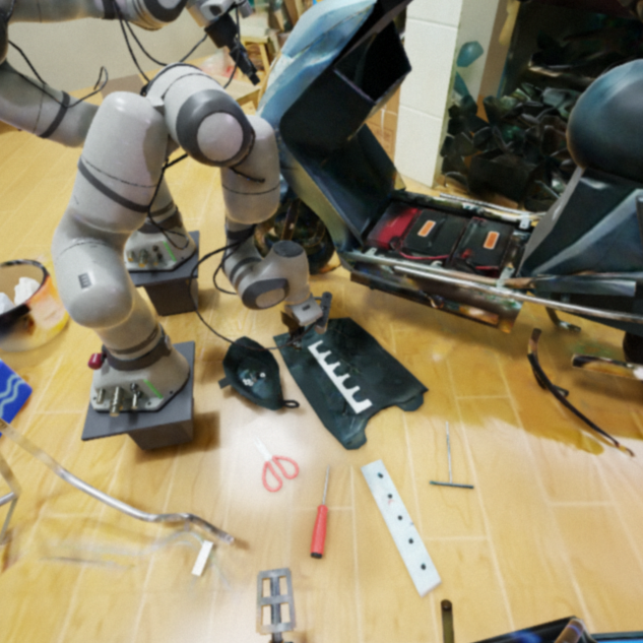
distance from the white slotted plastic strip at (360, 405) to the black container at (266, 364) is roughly 312 millimeters
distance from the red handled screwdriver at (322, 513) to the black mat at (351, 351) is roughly 472 millimeters
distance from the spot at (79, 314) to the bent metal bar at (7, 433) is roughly 326 millimeters
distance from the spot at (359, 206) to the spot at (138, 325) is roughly 641 millimeters
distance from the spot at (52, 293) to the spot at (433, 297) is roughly 1190 millimeters
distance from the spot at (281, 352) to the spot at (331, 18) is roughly 834 millimeters
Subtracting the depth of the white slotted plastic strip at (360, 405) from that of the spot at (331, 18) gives -386 millimeters.
